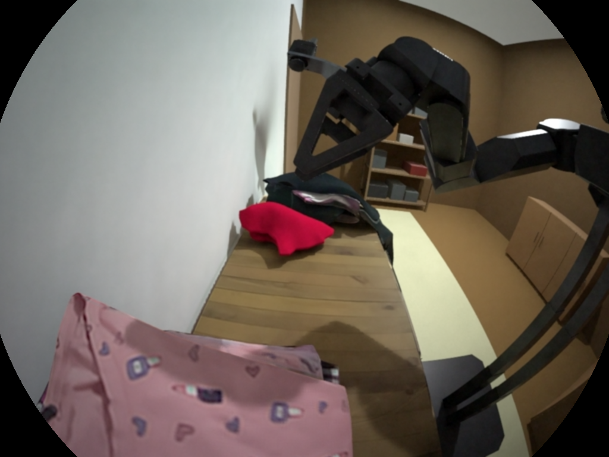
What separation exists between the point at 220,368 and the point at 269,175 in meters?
1.175

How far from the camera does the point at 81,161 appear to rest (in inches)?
5.89

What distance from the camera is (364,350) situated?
39.5 centimetres

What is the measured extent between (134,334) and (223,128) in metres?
0.554

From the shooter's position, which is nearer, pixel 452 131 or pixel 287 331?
pixel 452 131

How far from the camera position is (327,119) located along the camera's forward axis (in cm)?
22.1

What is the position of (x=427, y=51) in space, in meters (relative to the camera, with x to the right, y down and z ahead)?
(0.126, -0.182, 0.152)

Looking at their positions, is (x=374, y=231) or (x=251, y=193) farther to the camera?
(x=251, y=193)

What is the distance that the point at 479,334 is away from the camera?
1.191 metres

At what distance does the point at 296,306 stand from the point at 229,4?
817mm

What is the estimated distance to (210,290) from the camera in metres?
0.551

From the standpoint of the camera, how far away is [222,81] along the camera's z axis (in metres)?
0.463

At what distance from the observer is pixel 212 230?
547 mm

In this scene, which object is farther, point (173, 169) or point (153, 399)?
point (173, 169)

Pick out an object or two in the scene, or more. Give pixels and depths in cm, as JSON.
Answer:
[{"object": "red crumpled garment", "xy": [274, 218], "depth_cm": 66.5}]

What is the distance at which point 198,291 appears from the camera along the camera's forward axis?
48.1 centimetres

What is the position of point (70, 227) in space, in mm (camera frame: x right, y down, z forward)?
(-254, -1, 144)

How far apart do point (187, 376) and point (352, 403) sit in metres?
0.317
